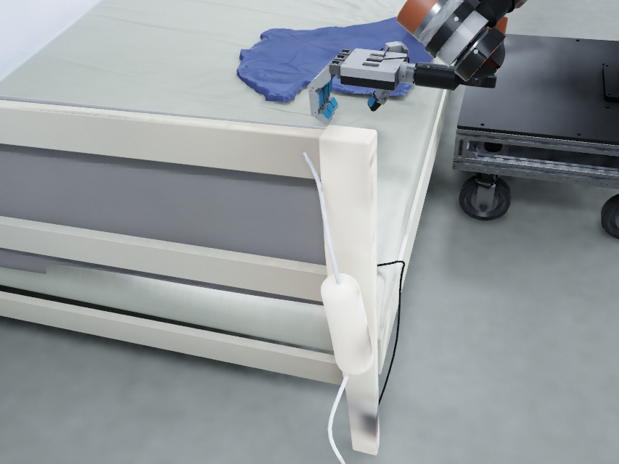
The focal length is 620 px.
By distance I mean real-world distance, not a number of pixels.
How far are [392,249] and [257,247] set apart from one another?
280 millimetres

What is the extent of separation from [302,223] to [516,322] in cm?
82.0

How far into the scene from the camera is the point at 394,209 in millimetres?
1211

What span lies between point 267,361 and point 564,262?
918mm

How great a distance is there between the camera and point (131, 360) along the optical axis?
1.52 m

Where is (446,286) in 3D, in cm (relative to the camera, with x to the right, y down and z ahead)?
(35.7, 14.3, 162.6)

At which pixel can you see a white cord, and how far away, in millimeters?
(313,170), 818 millimeters

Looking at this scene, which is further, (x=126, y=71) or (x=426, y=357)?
(x=126, y=71)

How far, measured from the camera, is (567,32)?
2.61 metres

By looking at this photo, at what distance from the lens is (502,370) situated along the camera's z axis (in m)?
1.43

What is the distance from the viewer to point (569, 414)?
4.390 ft

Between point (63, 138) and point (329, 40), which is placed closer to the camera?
point (63, 138)

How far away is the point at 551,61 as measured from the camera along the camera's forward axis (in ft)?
5.66

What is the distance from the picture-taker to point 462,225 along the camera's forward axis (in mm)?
1791

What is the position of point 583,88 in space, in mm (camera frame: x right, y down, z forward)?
(707, -369, 1610)

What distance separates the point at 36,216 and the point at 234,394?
0.61m

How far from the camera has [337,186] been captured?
81.2cm

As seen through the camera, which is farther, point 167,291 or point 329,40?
point 329,40
